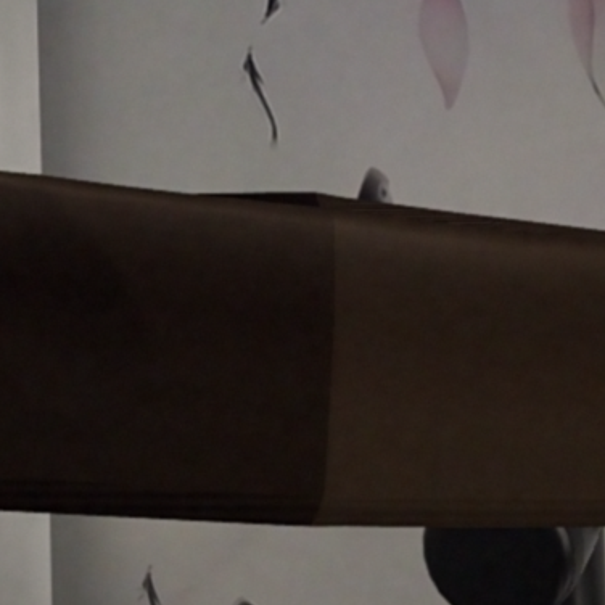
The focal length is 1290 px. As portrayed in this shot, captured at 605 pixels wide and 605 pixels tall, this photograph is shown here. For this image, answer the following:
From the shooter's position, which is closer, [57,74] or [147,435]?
[147,435]

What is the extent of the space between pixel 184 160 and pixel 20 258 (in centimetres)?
81.3

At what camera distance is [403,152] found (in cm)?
92.0

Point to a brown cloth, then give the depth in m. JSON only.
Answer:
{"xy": [427, 380], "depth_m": 0.159}

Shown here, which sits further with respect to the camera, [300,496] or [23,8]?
[23,8]

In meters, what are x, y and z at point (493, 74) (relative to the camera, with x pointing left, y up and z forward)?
(-0.128, 0.153, 0.904)

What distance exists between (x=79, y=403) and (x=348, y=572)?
788 millimetres

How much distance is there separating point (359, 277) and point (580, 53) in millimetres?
769

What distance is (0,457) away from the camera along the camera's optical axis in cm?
15.5

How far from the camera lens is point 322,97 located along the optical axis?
937 mm

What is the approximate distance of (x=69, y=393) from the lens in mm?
154

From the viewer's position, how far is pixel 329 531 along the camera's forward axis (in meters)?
0.923

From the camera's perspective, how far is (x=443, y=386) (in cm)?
16.0

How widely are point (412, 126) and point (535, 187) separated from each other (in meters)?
0.095

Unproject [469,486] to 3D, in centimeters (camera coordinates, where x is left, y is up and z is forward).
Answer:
(-2.1, -2.3, 16.2)

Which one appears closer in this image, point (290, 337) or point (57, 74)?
point (290, 337)

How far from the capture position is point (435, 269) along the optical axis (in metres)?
0.161

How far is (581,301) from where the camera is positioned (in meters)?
0.169
